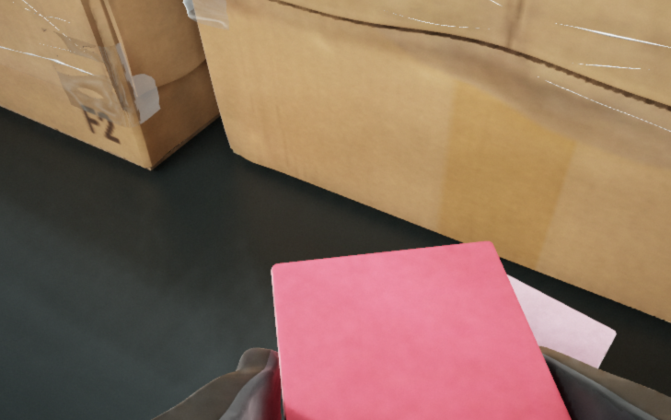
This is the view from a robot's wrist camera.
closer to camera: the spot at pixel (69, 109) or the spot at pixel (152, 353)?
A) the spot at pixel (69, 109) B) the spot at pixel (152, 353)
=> B) the spot at pixel (152, 353)
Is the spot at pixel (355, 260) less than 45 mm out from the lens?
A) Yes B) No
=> B) No
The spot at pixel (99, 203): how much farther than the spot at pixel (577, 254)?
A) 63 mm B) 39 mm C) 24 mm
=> A) 63 mm
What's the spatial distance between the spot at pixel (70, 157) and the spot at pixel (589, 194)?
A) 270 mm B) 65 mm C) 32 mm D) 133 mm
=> A) 270 mm
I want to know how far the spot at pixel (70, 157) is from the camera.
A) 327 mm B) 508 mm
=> A) 327 mm
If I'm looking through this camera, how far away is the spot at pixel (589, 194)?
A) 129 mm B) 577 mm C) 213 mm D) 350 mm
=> C) 213 mm
